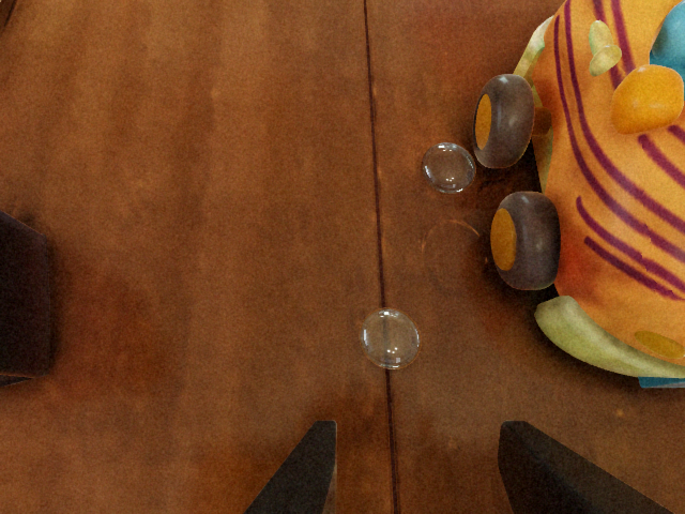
[request] Depth reading at the surface at 96,456?
[A] 179 mm
[B] 72 mm
[C] 113 mm
[reply] [C]
[request] How far does the surface at 316,361 lie from the point of view of this shot?
[A] 12 mm
[B] 27 mm
[C] 57 mm
[D] 122 mm
[reply] [D]
[request] The surface at 125,361 is less than 90 mm from camera, true?
[A] No
[B] Yes
[reply] [A]
[request] is the surface at 514,317 closer than 60 mm to the camera
[A] Yes
[B] No
[reply] [B]
[request] What depth does the camera see the surface at 559,127 at?
[A] 122 mm
[B] 61 mm
[reply] [A]
[request] Depth to the surface at 493,159, please.
[A] 551 mm
[B] 266 mm
[C] 129 mm
[reply] [C]
[request] How far is the surface at 493,159 located from the surface at 96,456?
[A] 50 mm
[B] 148 mm
[C] 86 mm
[reply] [B]
[request] Estimate the distance from the camera to the surface at 64,288.
[A] 219 mm
[B] 130 mm
[reply] [B]
